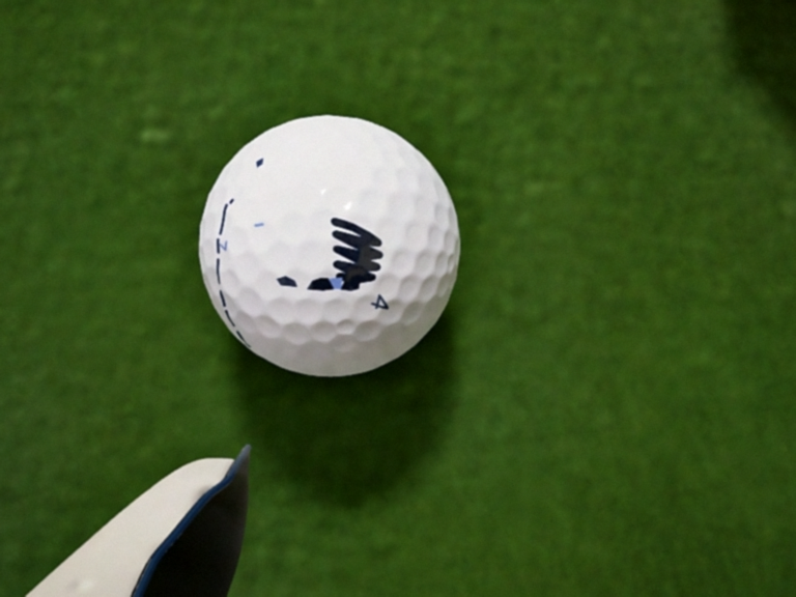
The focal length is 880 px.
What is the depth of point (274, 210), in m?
0.128
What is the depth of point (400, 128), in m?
0.170
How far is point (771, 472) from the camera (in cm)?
16.5
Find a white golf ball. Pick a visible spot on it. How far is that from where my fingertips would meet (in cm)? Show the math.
Where the fingertips would meet: at (374, 476), depth ≈ 10.4 cm
White golf ball: at (318, 204), depth ≈ 12.7 cm
Ahead = object depth - fingertip depth = 12.7 - 10.4 = 2.3 cm
Right of the fingertips ≈ -0.9 cm
Down from the fingertips ≈ -3.4 cm
Straight-line distance = √(ahead² + right² + down²) = √(2.3² + (-0.9)² + (-3.4)²) = 4.2 cm
